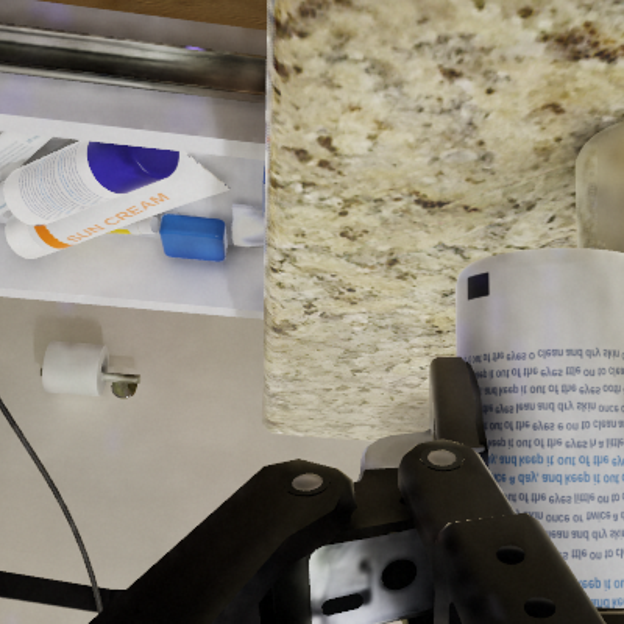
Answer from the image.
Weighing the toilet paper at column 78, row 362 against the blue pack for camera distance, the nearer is the blue pack.
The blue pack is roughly 4.6 cm across.
